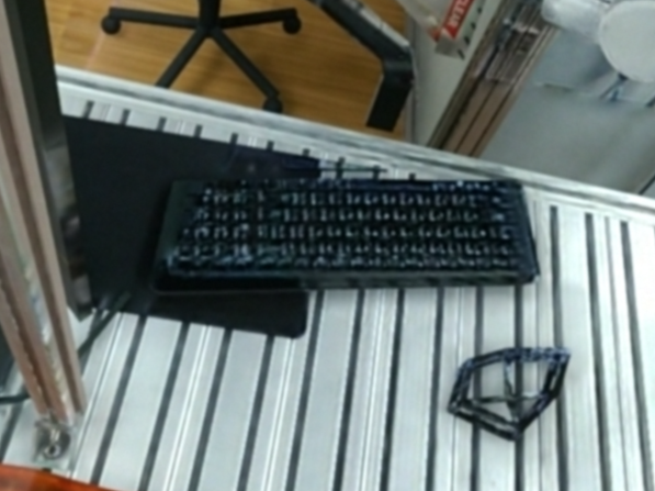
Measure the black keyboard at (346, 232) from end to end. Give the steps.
Actual span ≈ 38.5 cm
Opposite edges: (159, 237), (532, 229)
Apparent span = √((532 - 159)² + (237 - 229)²) = 373 px
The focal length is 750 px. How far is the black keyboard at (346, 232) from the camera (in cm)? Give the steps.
Depth = focal length · actual span / apparent span = 750 · 38.5 / 373 = 77.4 cm
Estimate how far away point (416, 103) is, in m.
1.780
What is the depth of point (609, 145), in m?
1.346
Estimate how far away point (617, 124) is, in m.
1.298
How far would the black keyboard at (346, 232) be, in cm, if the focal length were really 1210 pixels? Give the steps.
Depth = focal length · actual span / apparent span = 1210 · 38.5 / 373 = 124.9 cm
